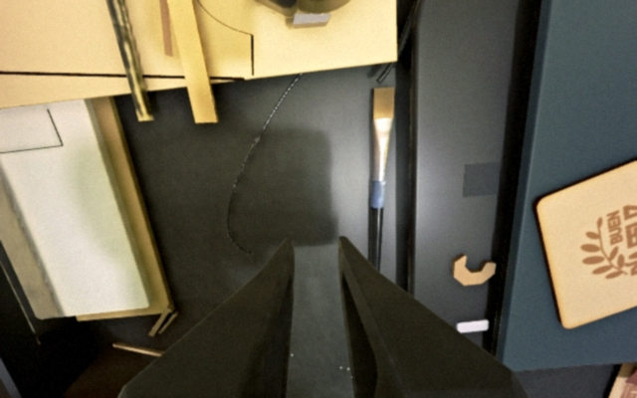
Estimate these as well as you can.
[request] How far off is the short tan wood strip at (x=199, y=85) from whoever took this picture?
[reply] 126 millimeters
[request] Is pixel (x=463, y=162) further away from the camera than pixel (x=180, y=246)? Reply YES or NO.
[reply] NO
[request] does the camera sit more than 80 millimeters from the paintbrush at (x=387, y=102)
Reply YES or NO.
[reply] YES
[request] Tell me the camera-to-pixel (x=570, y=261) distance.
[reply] 135 millimeters
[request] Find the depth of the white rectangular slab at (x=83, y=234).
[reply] 154 millimeters
